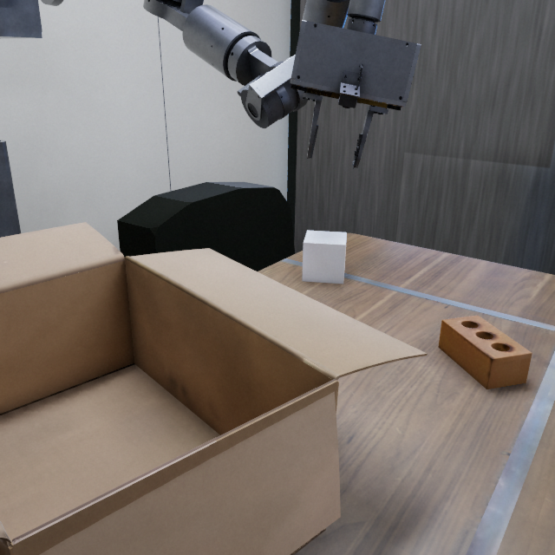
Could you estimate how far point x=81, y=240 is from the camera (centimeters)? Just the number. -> 60.0
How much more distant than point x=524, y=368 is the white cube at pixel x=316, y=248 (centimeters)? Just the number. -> 25.3
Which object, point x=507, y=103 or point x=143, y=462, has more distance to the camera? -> point x=507, y=103
